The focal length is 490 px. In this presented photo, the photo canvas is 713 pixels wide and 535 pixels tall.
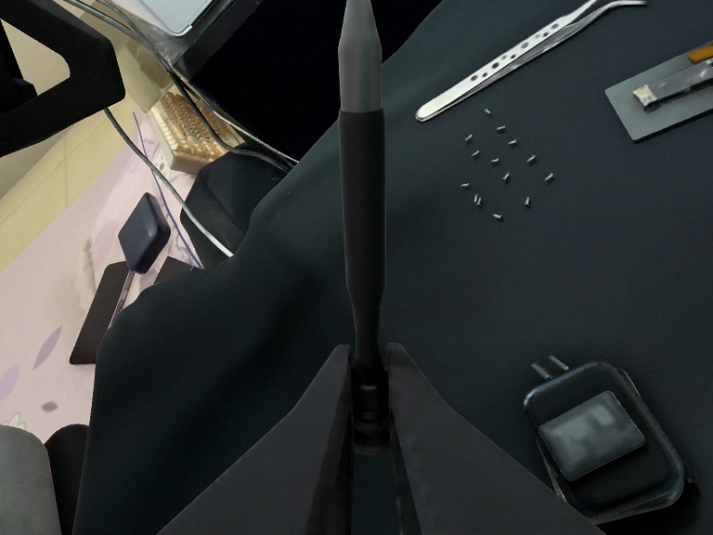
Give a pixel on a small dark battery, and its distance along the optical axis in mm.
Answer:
[586, 434], 150 mm

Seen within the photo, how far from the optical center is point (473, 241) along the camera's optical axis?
226 mm

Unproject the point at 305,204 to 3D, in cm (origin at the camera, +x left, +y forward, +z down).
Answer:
(3.1, 30.4, -3.9)

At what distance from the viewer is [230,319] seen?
0.334 metres

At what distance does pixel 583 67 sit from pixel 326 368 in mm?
219

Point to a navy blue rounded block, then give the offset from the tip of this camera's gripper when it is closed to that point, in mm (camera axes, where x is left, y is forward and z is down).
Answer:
(143, 247), offset (308, 588, -52)

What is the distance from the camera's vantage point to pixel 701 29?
0.216m

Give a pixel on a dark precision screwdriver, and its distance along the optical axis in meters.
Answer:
[363,197], 0.084 meters

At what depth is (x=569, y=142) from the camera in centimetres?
22.4

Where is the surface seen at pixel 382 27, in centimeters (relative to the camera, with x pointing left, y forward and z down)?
(-2.0, 36.7, -17.9)

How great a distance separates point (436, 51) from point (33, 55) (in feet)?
4.660

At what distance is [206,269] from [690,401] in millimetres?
322

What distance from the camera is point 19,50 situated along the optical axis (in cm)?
129.0

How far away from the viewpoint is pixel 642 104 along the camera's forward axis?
0.207 metres

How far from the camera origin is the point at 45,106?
0.139 meters

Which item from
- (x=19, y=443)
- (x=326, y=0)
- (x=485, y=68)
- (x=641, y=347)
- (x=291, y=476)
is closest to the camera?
(x=291, y=476)

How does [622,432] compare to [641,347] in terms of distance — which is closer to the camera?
[622,432]

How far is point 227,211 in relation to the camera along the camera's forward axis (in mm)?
504

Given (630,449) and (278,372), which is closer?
(630,449)

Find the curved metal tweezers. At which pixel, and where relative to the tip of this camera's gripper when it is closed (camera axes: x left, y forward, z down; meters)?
(532, 45), offset (-0.088, 0.138, -0.138)

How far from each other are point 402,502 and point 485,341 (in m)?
0.116
